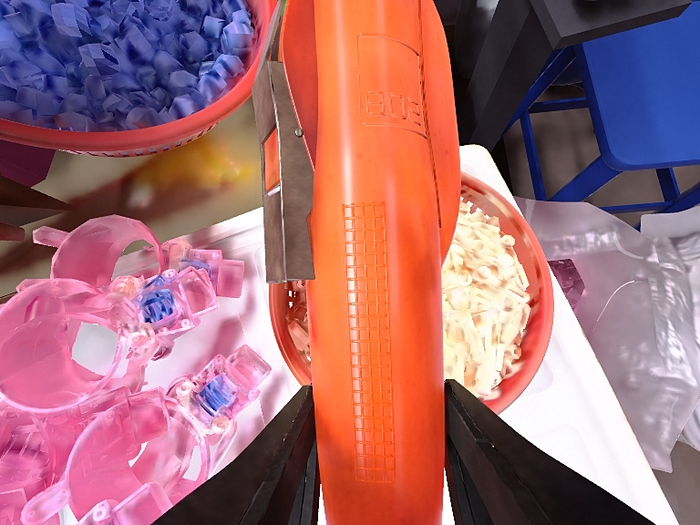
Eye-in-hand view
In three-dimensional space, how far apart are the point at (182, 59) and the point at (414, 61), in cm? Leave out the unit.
22.8
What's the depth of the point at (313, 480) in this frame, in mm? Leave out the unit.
80
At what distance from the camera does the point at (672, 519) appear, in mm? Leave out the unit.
161
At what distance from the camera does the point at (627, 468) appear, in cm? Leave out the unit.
16.7
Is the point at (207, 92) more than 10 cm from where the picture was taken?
Yes
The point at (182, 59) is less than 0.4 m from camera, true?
Yes
